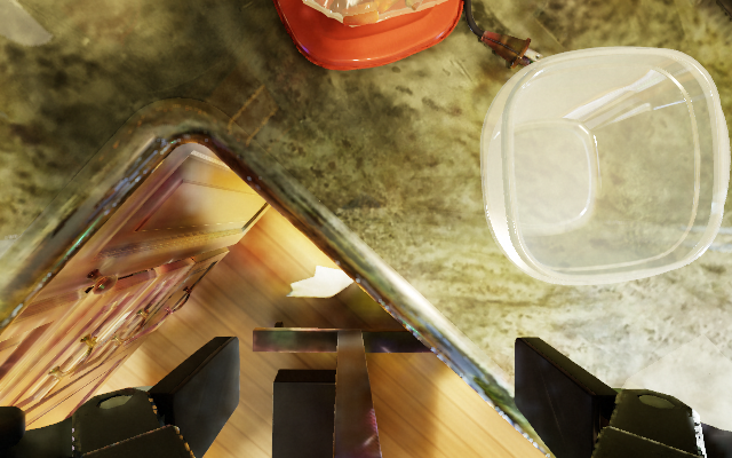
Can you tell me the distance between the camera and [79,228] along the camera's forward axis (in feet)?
1.008

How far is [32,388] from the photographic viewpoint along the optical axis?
58.8 cm

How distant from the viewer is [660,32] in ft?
1.052

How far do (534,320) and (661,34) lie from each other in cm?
28.5

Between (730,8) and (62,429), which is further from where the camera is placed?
(730,8)

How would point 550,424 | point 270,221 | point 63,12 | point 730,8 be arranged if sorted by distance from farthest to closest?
point 270,221 → point 730,8 → point 63,12 → point 550,424

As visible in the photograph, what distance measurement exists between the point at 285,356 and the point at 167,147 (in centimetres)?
107.0

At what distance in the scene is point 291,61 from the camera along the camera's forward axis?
30.2 cm

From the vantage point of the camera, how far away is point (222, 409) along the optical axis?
3.78 inches

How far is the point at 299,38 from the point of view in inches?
11.44

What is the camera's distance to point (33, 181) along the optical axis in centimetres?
29.5

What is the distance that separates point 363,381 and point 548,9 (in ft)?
2.409

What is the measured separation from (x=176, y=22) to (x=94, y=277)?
325 mm

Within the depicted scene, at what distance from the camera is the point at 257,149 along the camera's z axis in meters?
0.305

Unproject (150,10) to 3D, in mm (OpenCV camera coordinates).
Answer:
(-180, -182, 293)

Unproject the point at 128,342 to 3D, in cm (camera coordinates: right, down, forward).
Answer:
(-61.6, 29.5, 91.2)

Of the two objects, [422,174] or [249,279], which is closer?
[422,174]
